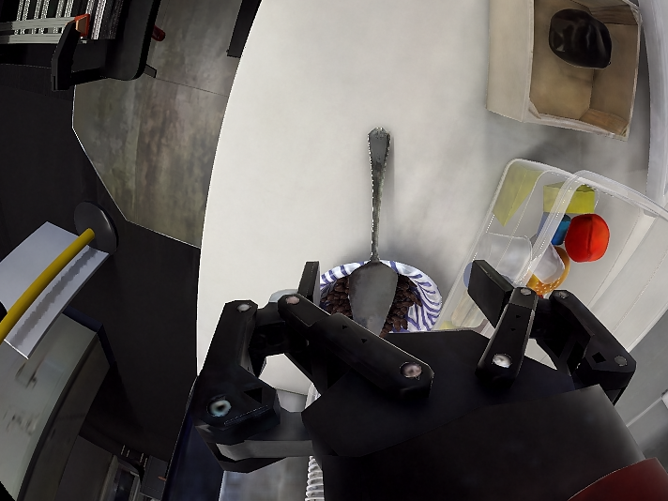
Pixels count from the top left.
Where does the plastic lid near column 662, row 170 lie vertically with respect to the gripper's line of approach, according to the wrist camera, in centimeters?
Up by 7.3 centimetres
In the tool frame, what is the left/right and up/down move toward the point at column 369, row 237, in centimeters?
Left by 0.2 centimetres, then down by 3.1 centimetres
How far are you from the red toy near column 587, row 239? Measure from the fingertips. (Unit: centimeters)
24.7 centimetres
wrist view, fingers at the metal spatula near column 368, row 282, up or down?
Down
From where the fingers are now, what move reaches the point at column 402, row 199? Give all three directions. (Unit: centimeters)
Right by 2.8 centimetres, then up by 1.1 centimetres, then forward by 12.0 centimetres
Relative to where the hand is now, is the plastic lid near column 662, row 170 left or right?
Right
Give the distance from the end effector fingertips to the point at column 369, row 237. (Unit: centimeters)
13.3 centimetres
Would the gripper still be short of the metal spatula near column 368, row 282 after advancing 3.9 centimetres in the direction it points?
Yep
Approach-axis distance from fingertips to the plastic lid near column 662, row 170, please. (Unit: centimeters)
2.4 centimetres
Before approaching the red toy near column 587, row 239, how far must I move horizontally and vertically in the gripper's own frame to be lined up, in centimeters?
Right by 23.5 centimetres, then down by 1.9 centimetres
